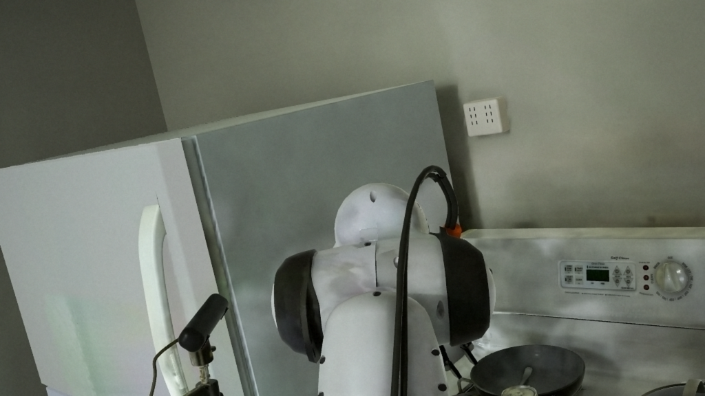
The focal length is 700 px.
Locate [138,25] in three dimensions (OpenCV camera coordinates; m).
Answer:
(-0.732, -0.591, 2.373)

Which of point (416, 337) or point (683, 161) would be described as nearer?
point (416, 337)

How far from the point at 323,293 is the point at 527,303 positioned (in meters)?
0.871

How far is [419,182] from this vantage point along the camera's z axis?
0.608 metres

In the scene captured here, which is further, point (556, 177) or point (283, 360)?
point (556, 177)

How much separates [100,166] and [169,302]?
0.828ft

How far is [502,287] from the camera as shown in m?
1.450

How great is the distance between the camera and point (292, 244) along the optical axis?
1.230m

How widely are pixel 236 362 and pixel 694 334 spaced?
81.6 cm

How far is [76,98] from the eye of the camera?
218.2 cm

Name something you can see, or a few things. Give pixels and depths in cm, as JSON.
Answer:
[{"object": "oven knob", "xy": [667, 274], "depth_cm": 120.6}]

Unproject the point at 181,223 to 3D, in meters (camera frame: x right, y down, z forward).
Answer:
(-0.261, 0.039, 1.061)

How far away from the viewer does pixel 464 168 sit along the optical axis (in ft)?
5.626

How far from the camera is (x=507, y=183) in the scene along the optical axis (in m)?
1.650

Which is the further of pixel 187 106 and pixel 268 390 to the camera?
pixel 187 106

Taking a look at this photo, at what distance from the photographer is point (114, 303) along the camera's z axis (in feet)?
4.051

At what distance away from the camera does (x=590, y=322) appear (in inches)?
54.61

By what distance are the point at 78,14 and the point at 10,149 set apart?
498mm
